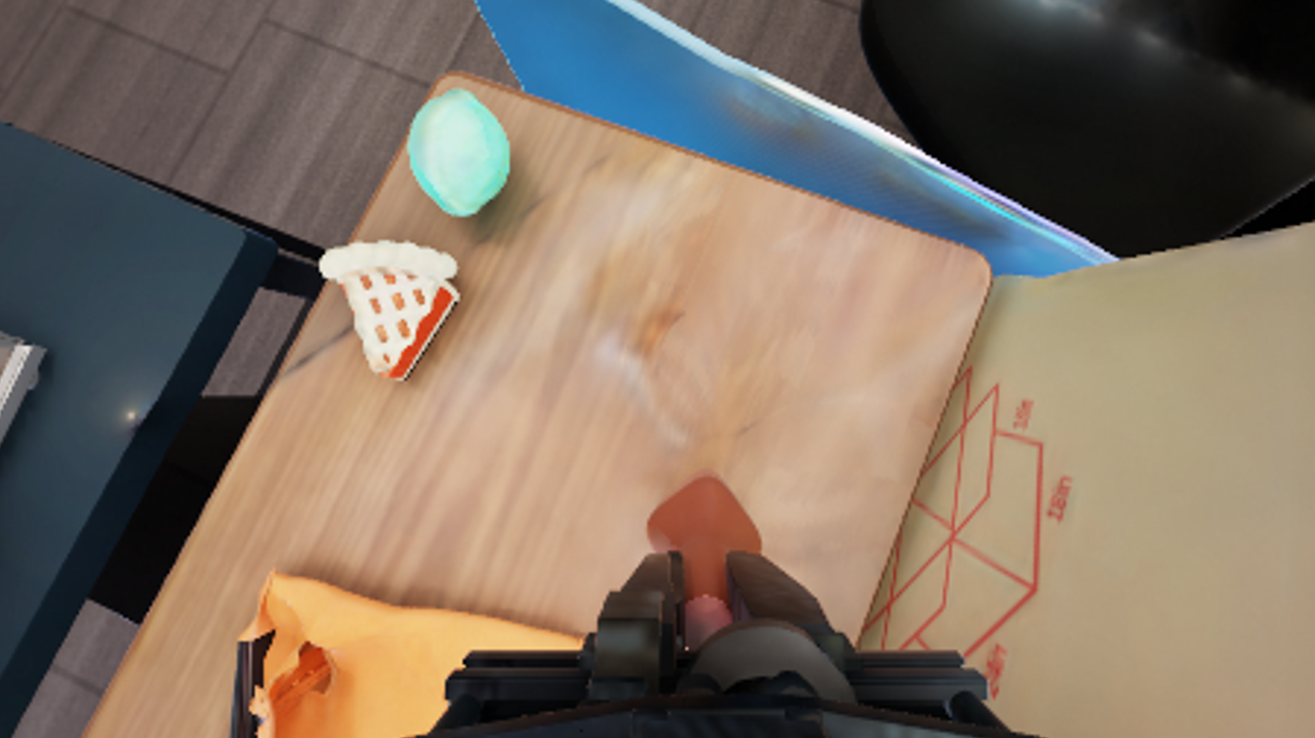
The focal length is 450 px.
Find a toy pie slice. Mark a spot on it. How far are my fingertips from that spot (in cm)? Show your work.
Where the fingertips would meet: pixel (704, 594), depth ≈ 12.8 cm
Toy pie slice: pixel (376, 285), depth ≈ 22.9 cm
Ahead = object depth - fingertip depth = 22.9 - 12.8 = 10.1 cm
Right of the fingertips ≈ -16.2 cm
Down from the fingertips ≈ -10.0 cm
Distance = sqrt(ahead^2 + right^2 + down^2) = sqrt(10.1^2 + (-16.2)^2 + (-10.0)^2) = 21.6 cm
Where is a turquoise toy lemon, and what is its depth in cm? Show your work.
Pixel: (470, 168)
Opposite edges: (423, 187), (494, 115)
Size in the image = sqrt((494 - 423)^2 + (187 - 115)^2) = 101 px
Real size ≈ 4.9 cm
Distance from the camera = focal length * real size / size in the image = 450 * 4.9 / 101 = 21.8 cm
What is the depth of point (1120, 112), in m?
0.493
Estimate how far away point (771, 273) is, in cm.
24.4
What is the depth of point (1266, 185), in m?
0.482
